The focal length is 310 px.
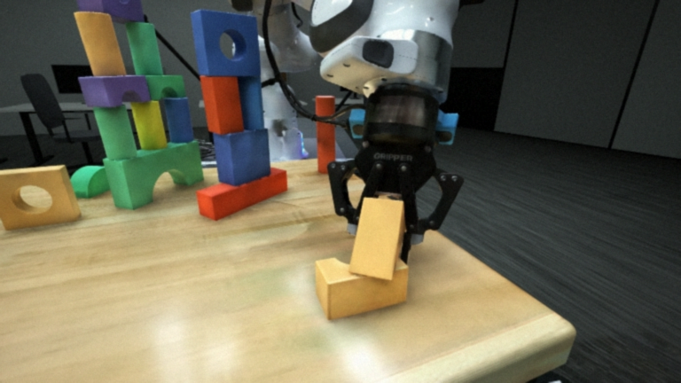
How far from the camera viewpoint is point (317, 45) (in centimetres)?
37.4

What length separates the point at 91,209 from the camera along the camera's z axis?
18.57 inches

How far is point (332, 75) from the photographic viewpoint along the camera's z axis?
1.016ft

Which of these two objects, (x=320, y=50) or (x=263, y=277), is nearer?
(x=263, y=277)

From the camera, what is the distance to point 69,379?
0.708 ft

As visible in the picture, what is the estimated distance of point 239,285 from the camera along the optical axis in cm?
31.2

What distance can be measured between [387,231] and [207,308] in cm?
17.4

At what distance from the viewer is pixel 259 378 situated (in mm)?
218

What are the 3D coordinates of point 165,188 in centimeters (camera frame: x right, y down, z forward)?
(-31.1, -0.6, 56.0)

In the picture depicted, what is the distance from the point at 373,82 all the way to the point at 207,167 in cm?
82.5

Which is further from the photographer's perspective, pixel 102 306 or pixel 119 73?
pixel 119 73

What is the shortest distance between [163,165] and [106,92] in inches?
5.32

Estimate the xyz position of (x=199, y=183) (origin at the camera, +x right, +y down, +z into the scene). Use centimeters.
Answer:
(-26.1, -1.4, 58.4)

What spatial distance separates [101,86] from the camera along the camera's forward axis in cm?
40.4

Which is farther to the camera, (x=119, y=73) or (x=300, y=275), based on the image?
(x=119, y=73)

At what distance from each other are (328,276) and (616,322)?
201.1 cm

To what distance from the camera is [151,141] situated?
49.9 centimetres
